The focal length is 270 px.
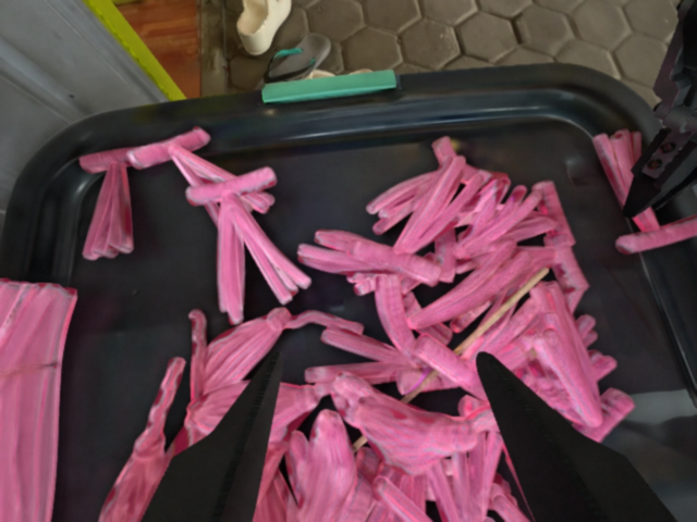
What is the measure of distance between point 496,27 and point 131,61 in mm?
850

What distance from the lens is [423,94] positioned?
215mm

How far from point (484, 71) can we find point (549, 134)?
7.3cm

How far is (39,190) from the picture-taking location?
20.2cm

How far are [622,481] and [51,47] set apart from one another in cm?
47.1

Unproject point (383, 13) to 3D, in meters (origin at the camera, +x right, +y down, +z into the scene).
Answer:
(0.097, -0.677, 0.747)

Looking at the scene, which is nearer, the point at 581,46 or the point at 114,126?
the point at 114,126

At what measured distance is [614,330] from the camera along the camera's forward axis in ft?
0.579

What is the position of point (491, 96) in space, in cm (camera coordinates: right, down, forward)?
(11.4, -13.1, 21.7)

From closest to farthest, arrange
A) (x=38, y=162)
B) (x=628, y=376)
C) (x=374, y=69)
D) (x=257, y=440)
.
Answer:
(x=257, y=440) < (x=628, y=376) < (x=38, y=162) < (x=374, y=69)

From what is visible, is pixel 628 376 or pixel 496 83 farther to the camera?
pixel 496 83

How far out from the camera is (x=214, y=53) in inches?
27.92

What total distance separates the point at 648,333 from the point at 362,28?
0.891 m

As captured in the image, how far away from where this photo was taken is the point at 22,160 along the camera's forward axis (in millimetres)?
227

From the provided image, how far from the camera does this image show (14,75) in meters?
0.239

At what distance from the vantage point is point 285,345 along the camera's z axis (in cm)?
17.8

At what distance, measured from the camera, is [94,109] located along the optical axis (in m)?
0.304
